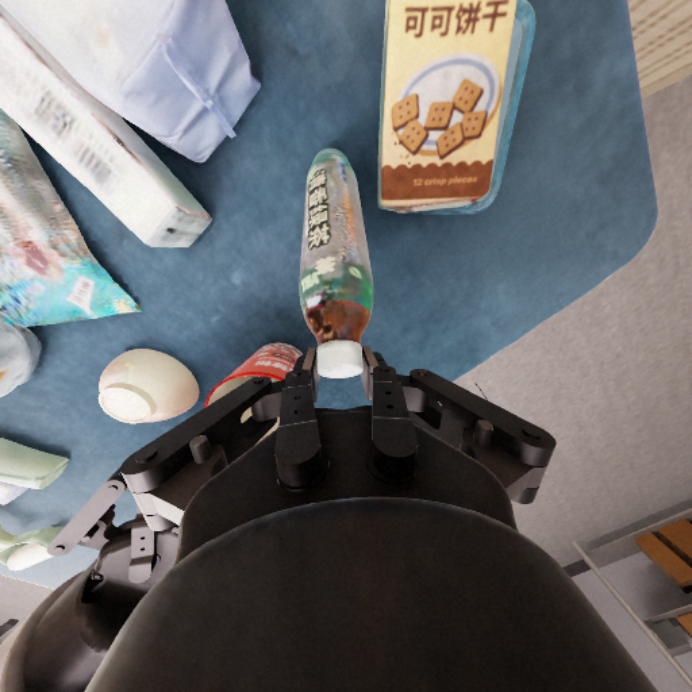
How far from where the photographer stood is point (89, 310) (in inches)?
10.42

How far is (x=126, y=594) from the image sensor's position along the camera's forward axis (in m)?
0.152

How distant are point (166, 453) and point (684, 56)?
102.2 centimetres

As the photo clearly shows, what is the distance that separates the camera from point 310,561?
0.071 ft

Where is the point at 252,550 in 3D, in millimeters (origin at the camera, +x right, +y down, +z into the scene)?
(-10, 22, 24)

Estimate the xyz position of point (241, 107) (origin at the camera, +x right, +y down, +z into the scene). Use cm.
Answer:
(-10.3, -23.5, 21.5)

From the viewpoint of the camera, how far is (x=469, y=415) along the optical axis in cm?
8.3

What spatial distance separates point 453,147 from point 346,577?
25.9 centimetres

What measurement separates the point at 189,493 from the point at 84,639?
0.618ft

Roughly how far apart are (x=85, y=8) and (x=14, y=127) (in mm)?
171

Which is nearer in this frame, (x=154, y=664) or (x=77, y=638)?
(x=154, y=664)

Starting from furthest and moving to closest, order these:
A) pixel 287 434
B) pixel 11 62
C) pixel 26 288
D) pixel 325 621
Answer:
pixel 26 288
pixel 11 62
pixel 287 434
pixel 325 621

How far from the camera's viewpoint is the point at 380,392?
0.086 m

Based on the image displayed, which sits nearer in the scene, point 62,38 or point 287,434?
point 287,434

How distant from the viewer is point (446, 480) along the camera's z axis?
0.057 metres

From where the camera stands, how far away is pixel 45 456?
357 mm

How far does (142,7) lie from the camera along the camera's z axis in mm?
130
